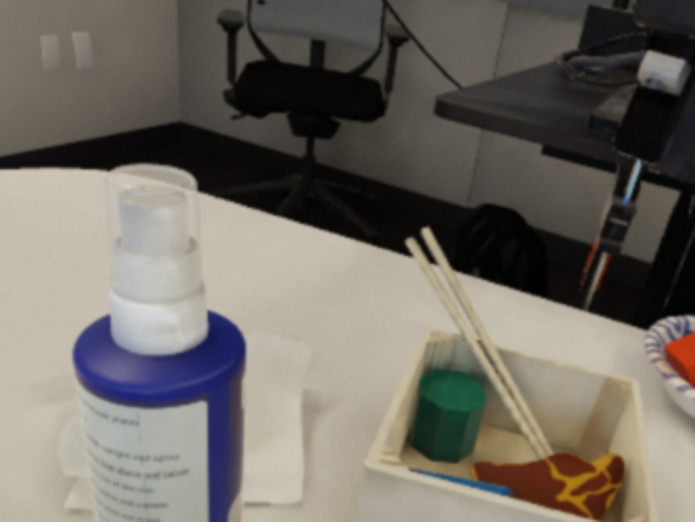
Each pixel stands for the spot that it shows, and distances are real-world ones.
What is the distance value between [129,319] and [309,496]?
0.598ft

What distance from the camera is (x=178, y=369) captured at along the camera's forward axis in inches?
7.66

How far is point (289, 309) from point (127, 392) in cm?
32.4

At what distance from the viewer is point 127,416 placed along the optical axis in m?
0.192

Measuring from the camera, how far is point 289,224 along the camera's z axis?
2.192 feet

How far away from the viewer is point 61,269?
1.746 feet

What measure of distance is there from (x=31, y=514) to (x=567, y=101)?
635mm

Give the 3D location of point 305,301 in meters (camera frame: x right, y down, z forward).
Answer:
(-0.032, 0.035, 0.527)

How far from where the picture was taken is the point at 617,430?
0.352 meters

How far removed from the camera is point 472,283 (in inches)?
23.38

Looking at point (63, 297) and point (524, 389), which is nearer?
point (524, 389)

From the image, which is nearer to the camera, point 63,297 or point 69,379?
point 69,379

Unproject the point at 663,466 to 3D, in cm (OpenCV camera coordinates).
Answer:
(20.6, 13.4, 37.6)

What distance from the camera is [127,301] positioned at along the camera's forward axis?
192mm

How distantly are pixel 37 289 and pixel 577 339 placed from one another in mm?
421

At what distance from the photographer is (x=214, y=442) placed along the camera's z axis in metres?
0.207

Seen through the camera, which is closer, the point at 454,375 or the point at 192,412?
the point at 192,412
